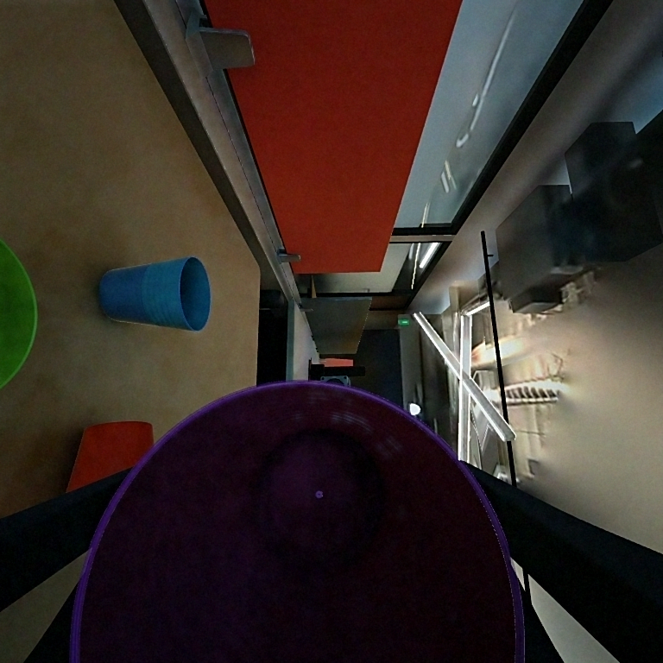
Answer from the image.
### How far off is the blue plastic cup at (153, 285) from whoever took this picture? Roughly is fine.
30 centimeters.

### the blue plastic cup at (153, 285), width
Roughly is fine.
6 centimeters.

